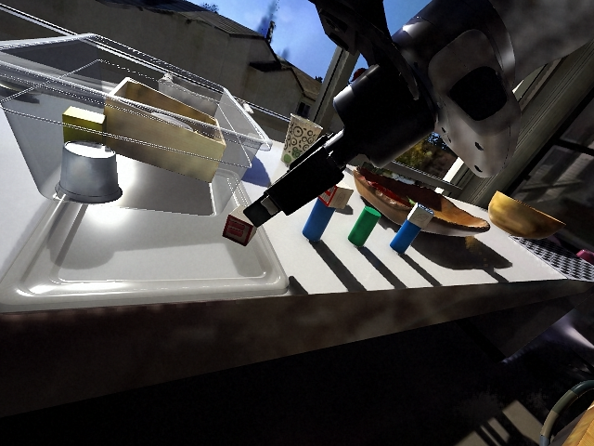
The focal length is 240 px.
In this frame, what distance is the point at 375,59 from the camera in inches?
6.73

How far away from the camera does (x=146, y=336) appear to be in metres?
0.199

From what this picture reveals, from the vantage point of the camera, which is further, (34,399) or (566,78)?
(566,78)

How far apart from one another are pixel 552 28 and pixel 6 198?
1.365ft

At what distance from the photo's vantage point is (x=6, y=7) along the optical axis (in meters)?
0.590

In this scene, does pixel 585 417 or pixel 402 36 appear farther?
pixel 585 417

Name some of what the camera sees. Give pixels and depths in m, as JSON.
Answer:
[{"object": "blue cylinder", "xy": [320, 216], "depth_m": 0.329}, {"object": "clear plastic bin", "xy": [104, 168], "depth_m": 0.217}, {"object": "black-and-white patterned mat", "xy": [544, 252], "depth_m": 0.946}, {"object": "green cylinder", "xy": [363, 231], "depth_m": 0.376}, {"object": "golden-brown bowl", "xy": [518, 222], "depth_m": 1.055}]

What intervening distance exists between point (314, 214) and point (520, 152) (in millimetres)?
1802

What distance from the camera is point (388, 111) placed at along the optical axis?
0.174 m

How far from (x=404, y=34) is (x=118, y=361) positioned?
32.9cm

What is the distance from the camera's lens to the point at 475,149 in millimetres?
150

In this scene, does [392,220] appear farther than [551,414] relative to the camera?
Yes

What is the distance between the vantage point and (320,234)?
13.65 inches

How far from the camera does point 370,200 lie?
60.0 centimetres

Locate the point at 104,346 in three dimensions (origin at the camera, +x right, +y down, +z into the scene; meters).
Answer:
(-0.143, 0.093, 0.188)

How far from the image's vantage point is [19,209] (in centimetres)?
21.1

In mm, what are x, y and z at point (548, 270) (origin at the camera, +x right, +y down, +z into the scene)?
(857, 164, 779)

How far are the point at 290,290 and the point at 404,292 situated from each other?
0.615 feet
